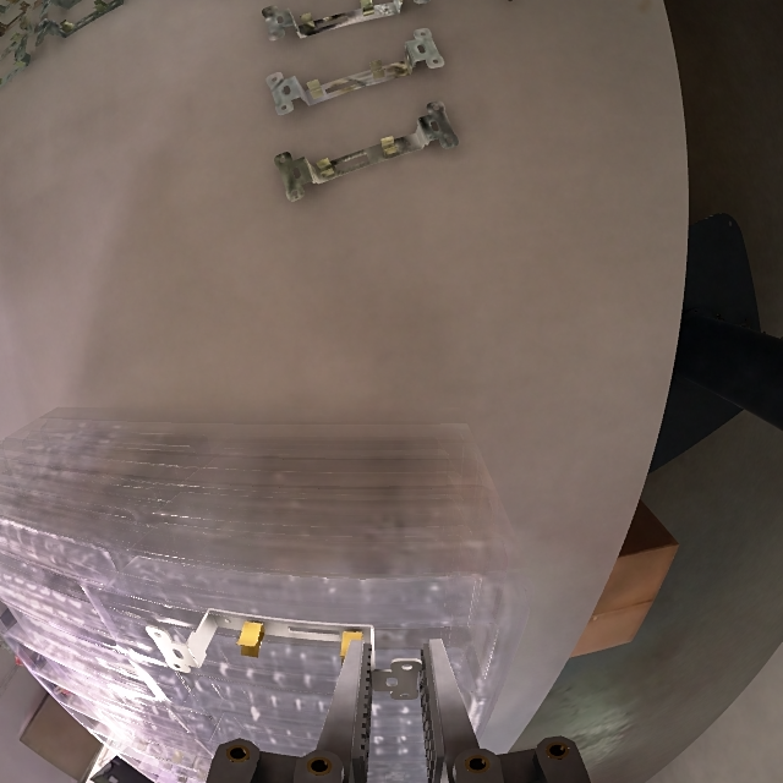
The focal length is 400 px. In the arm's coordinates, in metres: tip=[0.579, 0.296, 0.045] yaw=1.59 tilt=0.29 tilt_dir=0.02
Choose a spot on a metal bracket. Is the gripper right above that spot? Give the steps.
Metal bracket: at (425, 131)
Going straight down, the gripper lands at: (395, 613)
Gap right in the image ~ 0.017 m
Gap up in the image ~ 0.214 m
Image right, in the arm's axes = (cos(yaw), sin(yaw)) = (cos(1.59), sin(1.59)) = (-0.019, 1.000)
Image up, in the arm's axes = (-sin(yaw), cos(yaw)) = (-1.000, -0.019)
Move = gap right * image right + gap up * image up = 0.017 * (-0.019, 1.000) + 0.214 * (-1.000, -0.019) = (-0.214, 0.013) m
Goal = tip + move = (0.579, 0.296) + (-0.214, 0.013) = (0.365, 0.309) m
Distance to move = sqrt((-0.214)**2 + 0.013**2) = 0.214 m
Lined up (within 0.02 m)? 0.214 >= 0.02, so no
